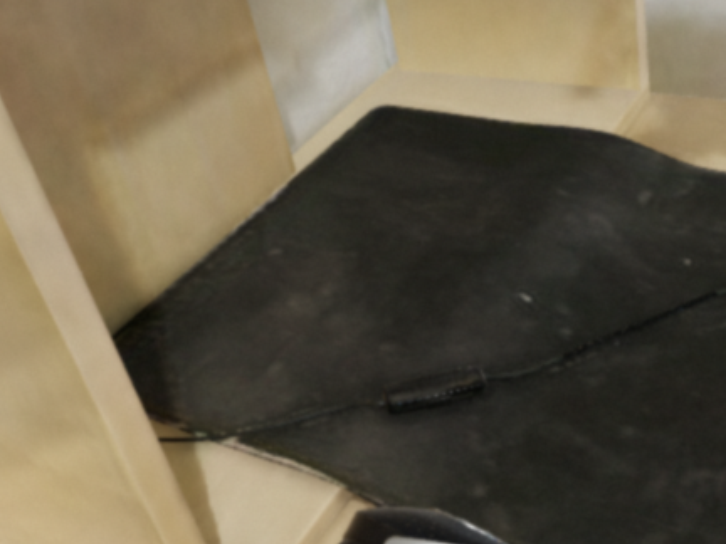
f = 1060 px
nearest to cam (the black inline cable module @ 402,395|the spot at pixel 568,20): black inline cable module @ 402,395
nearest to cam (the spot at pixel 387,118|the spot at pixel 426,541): spot at pixel 426,541
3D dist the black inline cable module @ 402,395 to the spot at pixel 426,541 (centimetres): 19.0
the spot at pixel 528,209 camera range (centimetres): 78.0
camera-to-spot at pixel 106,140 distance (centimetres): 73.1
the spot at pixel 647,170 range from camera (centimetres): 81.2
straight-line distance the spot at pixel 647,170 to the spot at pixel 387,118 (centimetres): 24.9
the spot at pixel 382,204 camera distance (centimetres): 83.4
